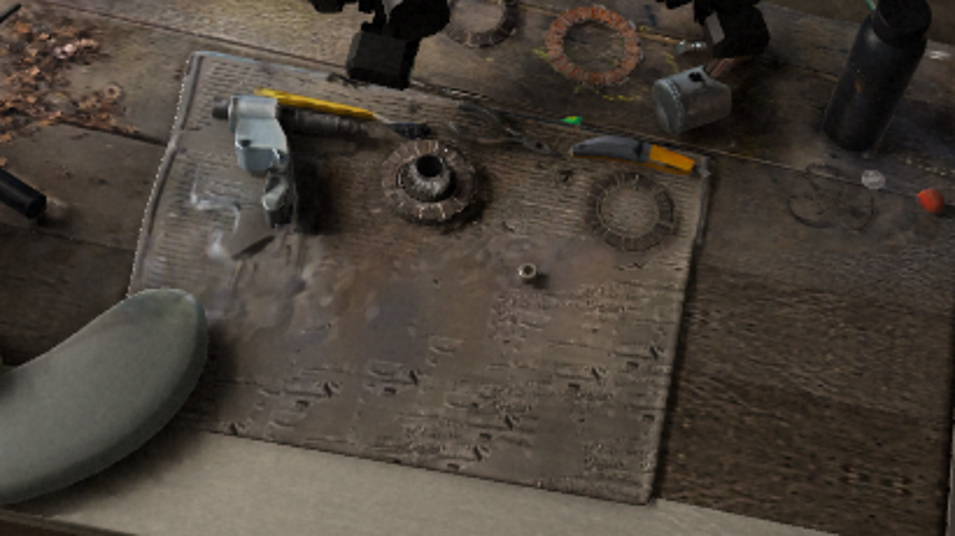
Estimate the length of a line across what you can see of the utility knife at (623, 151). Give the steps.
Physical size ~ 12.6 cm
Edge pixels: (580, 144), (696, 163)
Size in pixels = sqrt((696 - 580)**2 + (163 - 144)**2) = 118 px
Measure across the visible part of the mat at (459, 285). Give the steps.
Physical size ~ 54.9 cm
Edge pixels: (140, 229), (681, 325)
Size in pixels = sqrt((681 - 140)**2 + (325 - 229)**2) = 549 px
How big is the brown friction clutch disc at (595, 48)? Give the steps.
Physical size ~ 10.8 cm
Edge pixels: (552, 21), (633, 72)
Size in pixels = sqrt((633 - 552)**2 + (72 - 21)**2) = 96 px
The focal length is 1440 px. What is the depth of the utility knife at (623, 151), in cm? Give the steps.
Depth = focal length * physical size / size in pixels = 1440 * 12.6 / 118 = 153.8 cm
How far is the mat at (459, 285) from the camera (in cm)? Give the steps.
Depth = focal length * physical size / size in pixels = 1440 * 54.9 / 549 = 144.0 cm
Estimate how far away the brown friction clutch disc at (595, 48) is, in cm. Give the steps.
Depth = focal length * physical size / size in pixels = 1440 * 10.8 / 96 = 162.0 cm
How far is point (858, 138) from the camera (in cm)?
157.7
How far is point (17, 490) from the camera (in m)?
1.272
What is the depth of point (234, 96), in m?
1.446
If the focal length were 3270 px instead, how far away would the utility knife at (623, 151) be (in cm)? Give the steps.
Depth = focal length * physical size / size in pixels = 3270 * 12.6 / 118 = 349.2 cm
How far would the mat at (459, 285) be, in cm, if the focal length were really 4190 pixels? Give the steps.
Depth = focal length * physical size / size in pixels = 4190 * 54.9 / 549 = 419.0 cm
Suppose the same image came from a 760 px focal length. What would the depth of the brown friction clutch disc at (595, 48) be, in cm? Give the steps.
Depth = focal length * physical size / size in pixels = 760 * 10.8 / 96 = 85.5 cm
